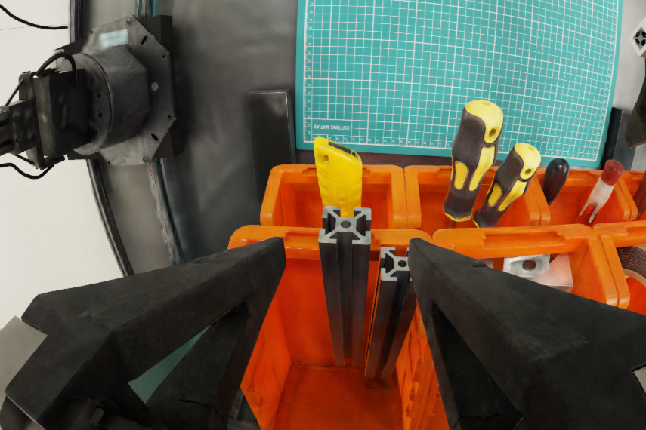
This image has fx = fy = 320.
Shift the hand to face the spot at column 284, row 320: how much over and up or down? 2.2 inches to the left; 4.6 inches down
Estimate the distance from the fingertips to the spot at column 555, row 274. Approximately 5.4 inches
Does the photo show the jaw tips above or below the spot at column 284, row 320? Above
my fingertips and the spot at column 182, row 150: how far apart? Approximately 14.9 inches
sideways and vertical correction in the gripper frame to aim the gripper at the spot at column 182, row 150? 9.8 inches to the left; 1.8 inches down
